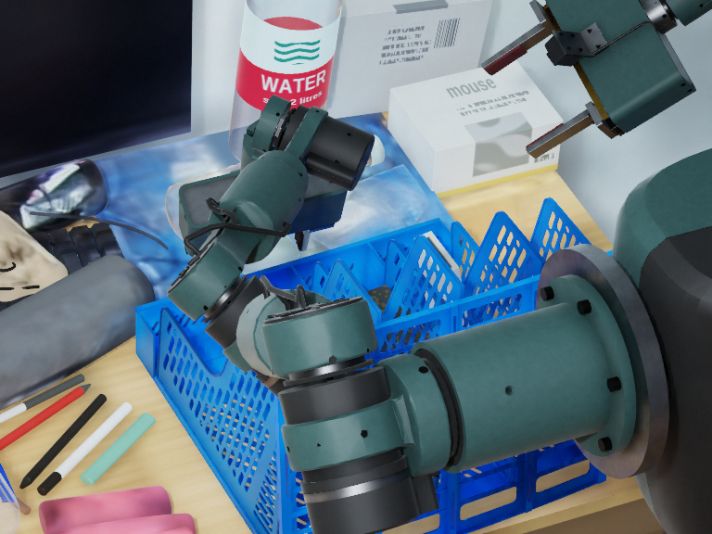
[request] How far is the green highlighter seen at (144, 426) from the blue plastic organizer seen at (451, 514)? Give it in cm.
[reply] 30
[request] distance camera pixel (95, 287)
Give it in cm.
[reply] 266
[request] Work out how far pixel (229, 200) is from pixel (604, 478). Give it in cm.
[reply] 50
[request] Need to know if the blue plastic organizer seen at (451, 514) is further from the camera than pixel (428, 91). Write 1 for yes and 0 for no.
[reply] 0
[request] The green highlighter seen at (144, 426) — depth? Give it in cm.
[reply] 261
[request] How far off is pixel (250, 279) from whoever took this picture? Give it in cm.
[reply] 224
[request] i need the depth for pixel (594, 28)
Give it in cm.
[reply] 252
